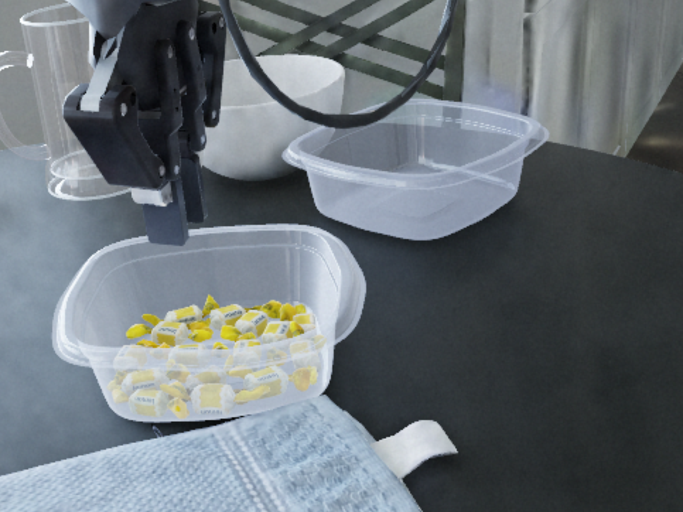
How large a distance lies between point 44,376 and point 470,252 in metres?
0.31

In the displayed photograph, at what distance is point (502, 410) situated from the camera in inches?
22.34

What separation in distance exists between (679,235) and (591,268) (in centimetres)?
8.0

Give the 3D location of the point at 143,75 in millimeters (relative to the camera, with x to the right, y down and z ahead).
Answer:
(-90, -82, 474)

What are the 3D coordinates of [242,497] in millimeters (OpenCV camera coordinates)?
(-48, 117, 497)

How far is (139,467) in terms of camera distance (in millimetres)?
526

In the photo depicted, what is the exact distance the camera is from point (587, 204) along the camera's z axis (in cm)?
82.0

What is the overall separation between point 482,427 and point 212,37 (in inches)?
9.71

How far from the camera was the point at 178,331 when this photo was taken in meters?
0.65

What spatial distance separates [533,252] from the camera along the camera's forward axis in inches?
29.46

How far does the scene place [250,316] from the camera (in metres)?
0.66

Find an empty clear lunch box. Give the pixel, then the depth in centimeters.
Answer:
(368, 184), 74.7 centimeters

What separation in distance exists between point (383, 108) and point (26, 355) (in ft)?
1.20

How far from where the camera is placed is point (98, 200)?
36.14 inches

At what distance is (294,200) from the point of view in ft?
2.88
